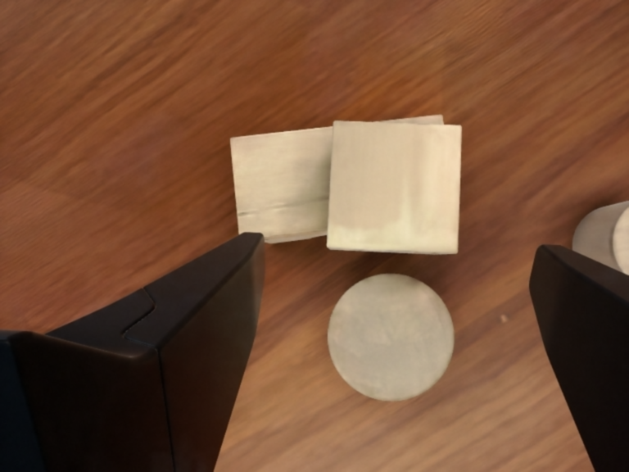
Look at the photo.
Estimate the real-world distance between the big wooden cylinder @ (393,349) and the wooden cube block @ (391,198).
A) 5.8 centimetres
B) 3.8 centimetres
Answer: B
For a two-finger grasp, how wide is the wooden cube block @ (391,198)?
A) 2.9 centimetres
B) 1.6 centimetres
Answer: A
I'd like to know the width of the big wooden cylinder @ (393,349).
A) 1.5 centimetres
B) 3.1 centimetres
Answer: B
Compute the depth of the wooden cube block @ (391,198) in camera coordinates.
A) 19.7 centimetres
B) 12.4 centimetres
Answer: B
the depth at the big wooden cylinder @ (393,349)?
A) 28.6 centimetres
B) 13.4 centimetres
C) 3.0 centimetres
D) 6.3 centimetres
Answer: B
